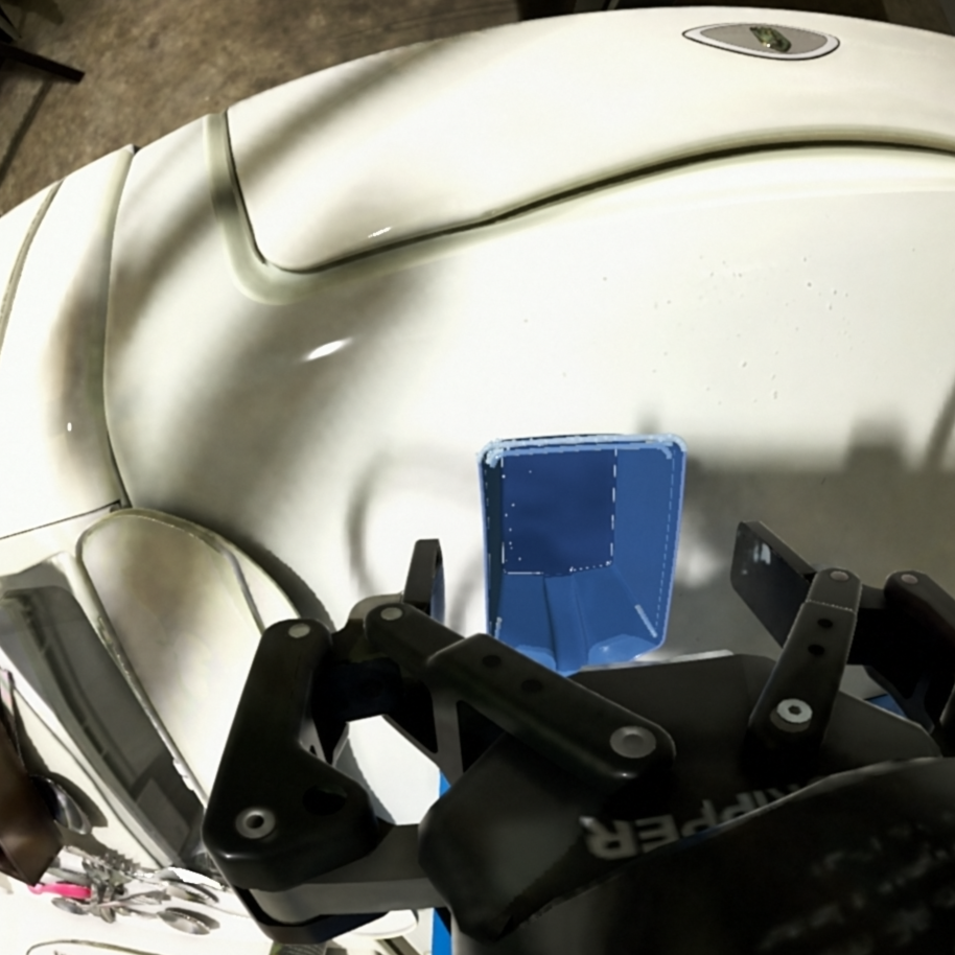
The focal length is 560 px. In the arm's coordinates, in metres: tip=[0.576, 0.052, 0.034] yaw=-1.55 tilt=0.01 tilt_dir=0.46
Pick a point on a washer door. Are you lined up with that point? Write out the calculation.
Washer door: pixel (590, 118)
Going straight down, the gripper lands at: (566, 497)
Error right in the picture ≈ 0.017 m
Error up in the picture ≈ 0.148 m
Picture right, in the arm's axes = (cos(yaw), sin(yaw)) = (cos(-1.55), sin(-1.55)) = (0.021, -1.000)
Picture up, in the arm's axes = (-sin(yaw), cos(yaw)) = (1.000, 0.021)
Move = error right × picture right + error up × picture up = 0.017 × (0.021, -1.000) + 0.148 × (1.000, 0.021) = (0.148, -0.014) m
New position = tip + move = (0.576, 0.052) + (0.148, -0.014) = (0.724, 0.038) m
Length of the move = √(0.148² + (-0.014)²) = 0.149 m
Lined up (within 0.02 m)? 0.149 ≥ 0.02, so no
